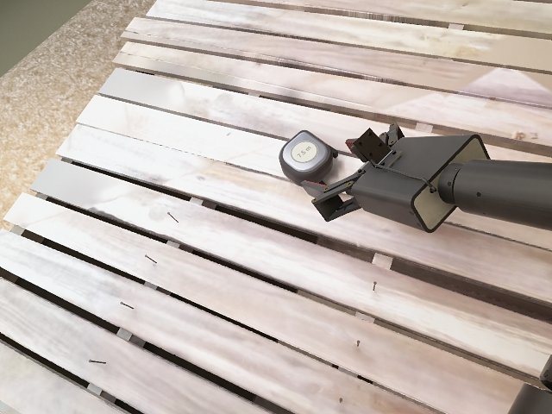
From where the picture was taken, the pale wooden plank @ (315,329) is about 49.2 cm away.
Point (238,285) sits 53.9 cm from the camera.
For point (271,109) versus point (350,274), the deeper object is point (271,109).
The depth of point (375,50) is 68.7 cm.
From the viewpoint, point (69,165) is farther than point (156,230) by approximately 10.1 cm.
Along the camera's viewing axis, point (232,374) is 49.0 cm out.
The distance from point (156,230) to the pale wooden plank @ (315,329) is 30.7 cm.
